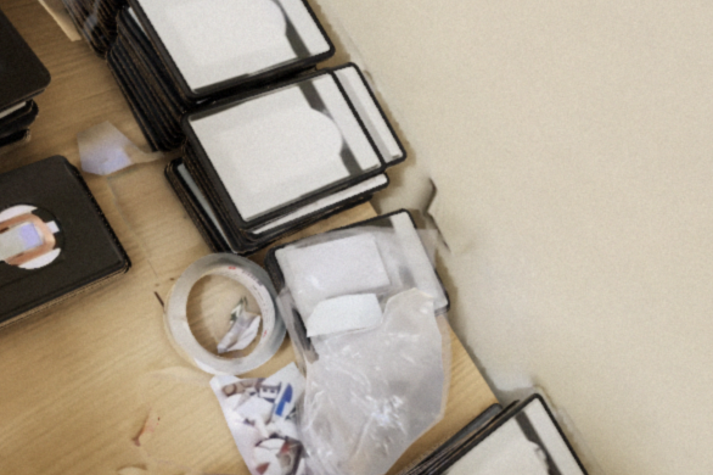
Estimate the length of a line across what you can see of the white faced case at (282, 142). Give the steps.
Actual size ≈ 10.4 cm
Opposite edges: (260, 89), (308, 205)
Size in the image = √((308 − 260)² + (205 − 89)²) = 126 px
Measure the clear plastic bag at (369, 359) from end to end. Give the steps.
Actual size ≈ 20.7 cm
Opposite edges: (351, 227), (386, 471)
Size in the image = √((386 − 351)² + (471 − 227)²) = 246 px
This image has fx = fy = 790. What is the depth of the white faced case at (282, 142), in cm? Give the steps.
Distance = focal length × actual size ÷ size in the image = 790 × 10.4 ÷ 126 = 65.2 cm
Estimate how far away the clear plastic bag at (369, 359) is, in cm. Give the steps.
Distance = focal length × actual size ÷ size in the image = 790 × 20.7 ÷ 246 = 66.5 cm
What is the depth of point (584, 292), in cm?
67.9
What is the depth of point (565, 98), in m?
0.604
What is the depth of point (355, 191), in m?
0.683
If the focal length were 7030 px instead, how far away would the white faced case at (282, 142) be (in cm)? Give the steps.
Distance = focal length × actual size ÷ size in the image = 7030 × 10.4 ÷ 126 = 580.3 cm
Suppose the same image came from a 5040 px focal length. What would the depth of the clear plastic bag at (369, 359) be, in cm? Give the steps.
Distance = focal length × actual size ÷ size in the image = 5040 × 20.7 ÷ 246 = 424.1 cm
